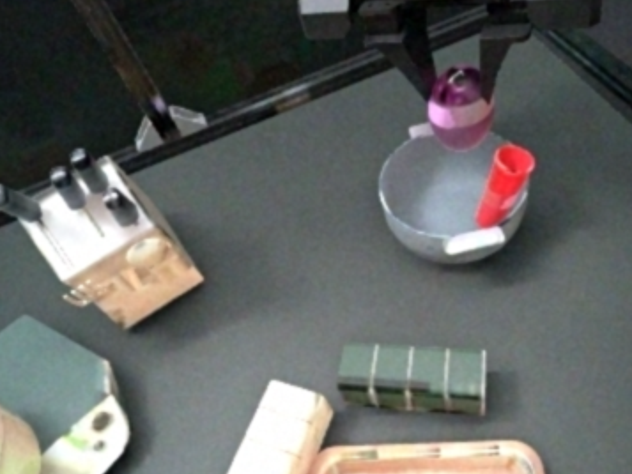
1. Work out how far the black handled knife at (4,202) is from the camera's viewpoint.
a. 253.9 cm
b. 131.5 cm
c. 68.1 cm
d. 35.2 cm
d.
2. Quick one: the white box at (268,466) nearer the lens than the red cup at (510,163)?
a. Yes
b. No
a.
3. What distance separates the purple round toy at (464,126) from the camera?
a. 25.1 cm
b. 38.7 cm
c. 16.3 cm
d. 59.6 cm
b.
4. Distance from the black handled knife at (4,202) to the red cup at (510,163)?
a. 19.3 cm
b. 34.1 cm
c. 10.9 cm
b.
5. What's the range from the camera to the dark green striped block at (439,368)?
a. 54.5 cm
b. 35.7 cm
b.
6. Pixel (158,292) — depth?
a. 47.3 cm
b. 16.0 cm
c. 27.5 cm
d. 81.4 cm
a.
7. What is the range offset of pixel (13,306) behind pixel (447,131)?
a. 21.7 cm
b. 51.8 cm
c. 14.1 cm
d. 33.5 cm
c.
